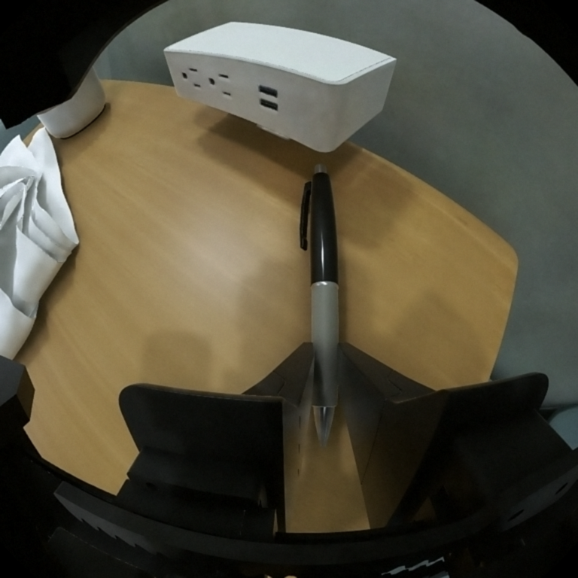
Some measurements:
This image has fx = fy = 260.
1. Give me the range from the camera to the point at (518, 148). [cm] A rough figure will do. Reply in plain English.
It's 15 centimetres away.
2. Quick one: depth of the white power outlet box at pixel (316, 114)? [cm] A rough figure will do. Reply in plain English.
About 10 centimetres from the camera.
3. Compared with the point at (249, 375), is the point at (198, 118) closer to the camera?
No.
